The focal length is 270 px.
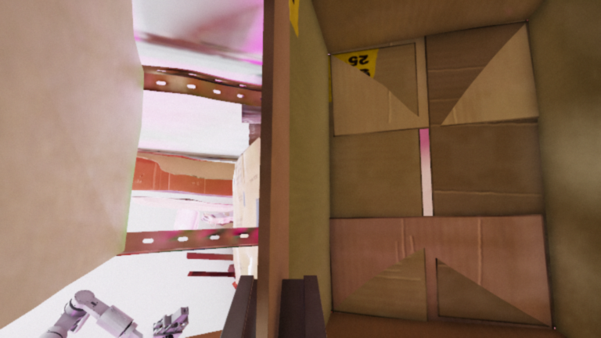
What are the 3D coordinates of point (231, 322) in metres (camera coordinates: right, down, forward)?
(-0.020, 0.045, 0.080)

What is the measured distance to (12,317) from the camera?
0.14 metres

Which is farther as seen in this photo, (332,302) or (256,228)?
(256,228)

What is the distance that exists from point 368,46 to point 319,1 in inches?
3.85

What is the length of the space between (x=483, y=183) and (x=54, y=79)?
1.151ft

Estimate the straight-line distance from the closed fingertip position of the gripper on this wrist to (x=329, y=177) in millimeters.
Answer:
222

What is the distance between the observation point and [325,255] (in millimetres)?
273

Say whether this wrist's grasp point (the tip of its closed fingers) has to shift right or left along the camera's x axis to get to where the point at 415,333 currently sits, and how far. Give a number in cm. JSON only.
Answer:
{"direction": "right", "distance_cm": 11.3}

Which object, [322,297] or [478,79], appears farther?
[478,79]

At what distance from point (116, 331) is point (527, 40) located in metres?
1.32

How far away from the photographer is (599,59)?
0.19m

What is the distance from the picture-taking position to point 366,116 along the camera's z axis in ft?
1.01

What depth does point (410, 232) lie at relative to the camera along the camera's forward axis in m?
0.28

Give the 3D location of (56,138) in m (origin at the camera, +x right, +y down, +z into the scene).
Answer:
(-0.152, -0.019, 0.168)

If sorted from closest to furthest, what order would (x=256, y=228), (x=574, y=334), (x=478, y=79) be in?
(x=574, y=334)
(x=478, y=79)
(x=256, y=228)

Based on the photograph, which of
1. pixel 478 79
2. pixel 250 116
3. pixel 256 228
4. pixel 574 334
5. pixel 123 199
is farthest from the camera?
pixel 250 116

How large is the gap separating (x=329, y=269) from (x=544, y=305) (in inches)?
7.81

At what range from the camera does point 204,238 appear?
1.569ft

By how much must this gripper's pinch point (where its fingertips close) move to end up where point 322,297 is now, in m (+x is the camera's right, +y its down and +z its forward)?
(0.028, 0.071, 0.153)

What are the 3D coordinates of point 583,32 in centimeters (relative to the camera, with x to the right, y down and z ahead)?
(21.5, -10.4, 20.5)

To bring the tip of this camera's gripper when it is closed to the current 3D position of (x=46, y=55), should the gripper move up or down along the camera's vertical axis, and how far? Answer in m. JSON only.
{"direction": "up", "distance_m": 0.110}

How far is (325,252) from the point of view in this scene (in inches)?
10.92

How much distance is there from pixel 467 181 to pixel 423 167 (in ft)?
0.44

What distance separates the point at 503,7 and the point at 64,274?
44.1 centimetres

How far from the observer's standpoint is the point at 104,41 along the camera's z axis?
0.785 ft

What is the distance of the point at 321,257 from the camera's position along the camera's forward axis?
0.829 ft
